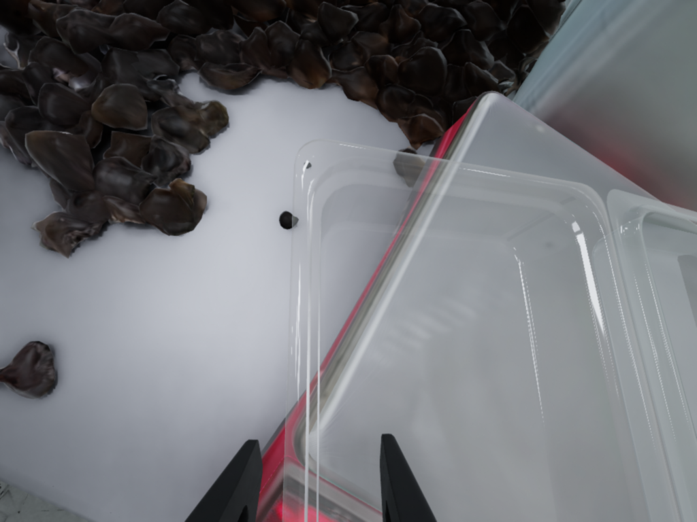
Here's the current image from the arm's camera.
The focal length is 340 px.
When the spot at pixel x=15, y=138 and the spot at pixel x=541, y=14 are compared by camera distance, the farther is the spot at pixel x=541, y=14.
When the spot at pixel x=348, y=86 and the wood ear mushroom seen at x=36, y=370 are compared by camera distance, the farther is the spot at pixel x=348, y=86.
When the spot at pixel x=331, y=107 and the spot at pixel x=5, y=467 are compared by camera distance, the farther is the spot at pixel x=331, y=107.
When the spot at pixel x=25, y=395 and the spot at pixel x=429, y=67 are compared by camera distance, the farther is the spot at pixel x=429, y=67.
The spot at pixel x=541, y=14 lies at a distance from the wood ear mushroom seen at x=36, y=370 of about 19 in.
